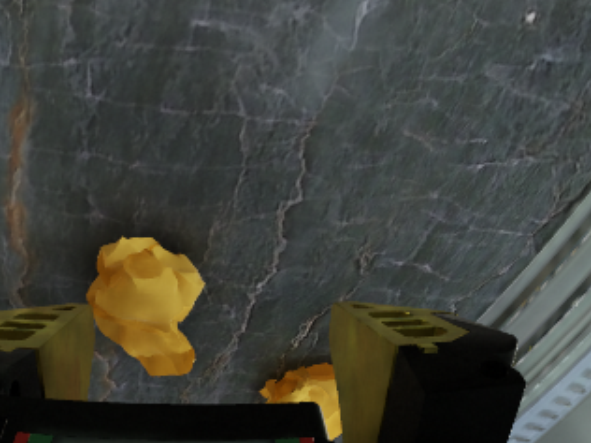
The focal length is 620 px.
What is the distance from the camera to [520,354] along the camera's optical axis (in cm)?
28.8

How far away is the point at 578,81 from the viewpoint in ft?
0.632

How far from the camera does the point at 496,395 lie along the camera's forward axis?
107 mm

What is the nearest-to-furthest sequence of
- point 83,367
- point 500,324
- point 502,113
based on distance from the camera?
point 83,367 < point 502,113 < point 500,324

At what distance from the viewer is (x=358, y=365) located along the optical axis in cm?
14.7

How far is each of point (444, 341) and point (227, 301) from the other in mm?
106

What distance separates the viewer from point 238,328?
221 millimetres

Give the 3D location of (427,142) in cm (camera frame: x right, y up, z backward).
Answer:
(4.2, 2.4, -19.2)

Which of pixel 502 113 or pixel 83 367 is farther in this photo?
pixel 502 113

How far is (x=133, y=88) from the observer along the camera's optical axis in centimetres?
16.0

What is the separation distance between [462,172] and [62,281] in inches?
5.39

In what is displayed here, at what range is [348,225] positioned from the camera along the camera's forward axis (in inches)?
8.04

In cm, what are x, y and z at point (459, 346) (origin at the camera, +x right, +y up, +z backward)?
(3.2, -2.5, -11.8)

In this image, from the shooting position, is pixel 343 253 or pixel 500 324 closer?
pixel 343 253

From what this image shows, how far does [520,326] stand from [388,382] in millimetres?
166

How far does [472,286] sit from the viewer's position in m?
0.237

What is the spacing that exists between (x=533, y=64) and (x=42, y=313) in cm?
16.2
